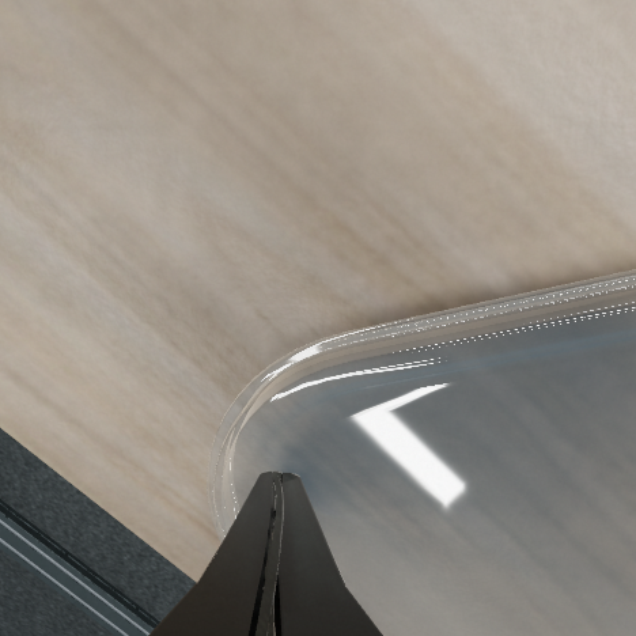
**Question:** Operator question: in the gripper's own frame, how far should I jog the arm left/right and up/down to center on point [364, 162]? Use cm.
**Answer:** Right by 1.4cm and up by 5.8cm.

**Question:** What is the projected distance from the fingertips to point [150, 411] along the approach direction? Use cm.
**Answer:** 1.3cm.

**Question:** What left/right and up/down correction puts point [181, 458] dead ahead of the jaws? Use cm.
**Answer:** Left by 1.9cm and up by 0.1cm.

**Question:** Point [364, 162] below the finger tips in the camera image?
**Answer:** No.

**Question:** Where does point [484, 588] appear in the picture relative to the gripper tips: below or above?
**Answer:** Below.

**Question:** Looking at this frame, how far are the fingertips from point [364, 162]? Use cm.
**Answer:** 6.1cm.

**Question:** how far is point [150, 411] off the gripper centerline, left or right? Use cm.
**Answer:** Left by 2.4cm.

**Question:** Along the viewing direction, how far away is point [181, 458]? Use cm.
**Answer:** 10.7cm.

